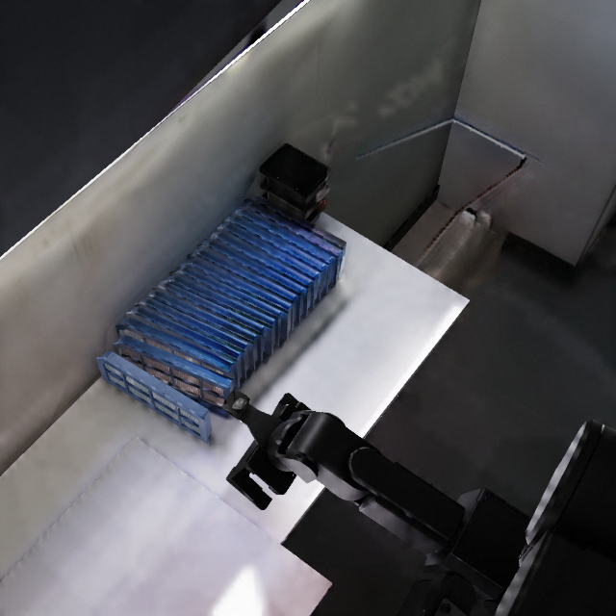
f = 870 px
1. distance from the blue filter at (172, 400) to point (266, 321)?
20 centimeters
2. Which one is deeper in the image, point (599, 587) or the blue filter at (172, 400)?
the blue filter at (172, 400)
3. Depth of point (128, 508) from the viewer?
128 centimeters
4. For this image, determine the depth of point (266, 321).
138 centimeters
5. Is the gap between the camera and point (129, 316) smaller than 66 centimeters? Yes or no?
no
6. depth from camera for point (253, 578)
123 centimeters
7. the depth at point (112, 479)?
131 centimeters
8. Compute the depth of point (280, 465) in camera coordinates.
109 centimeters
